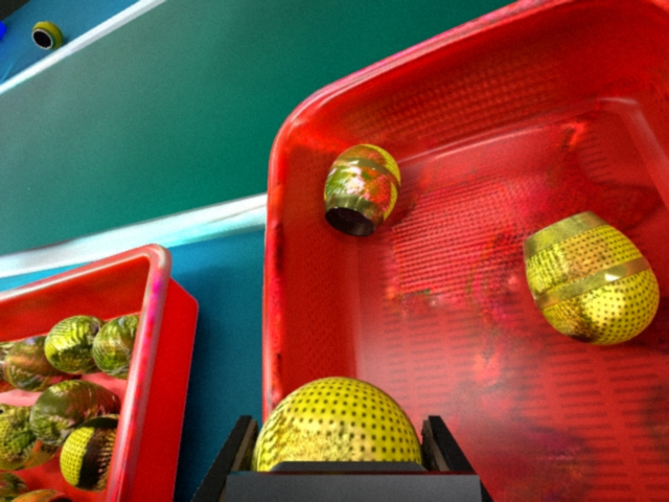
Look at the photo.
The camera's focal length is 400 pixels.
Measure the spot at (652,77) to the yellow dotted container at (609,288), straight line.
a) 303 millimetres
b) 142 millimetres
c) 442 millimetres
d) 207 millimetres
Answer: b
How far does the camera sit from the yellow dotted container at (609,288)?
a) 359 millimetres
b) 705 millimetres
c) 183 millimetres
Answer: c
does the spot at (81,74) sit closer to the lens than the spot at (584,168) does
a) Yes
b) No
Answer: b
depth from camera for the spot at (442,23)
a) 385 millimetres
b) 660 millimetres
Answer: a
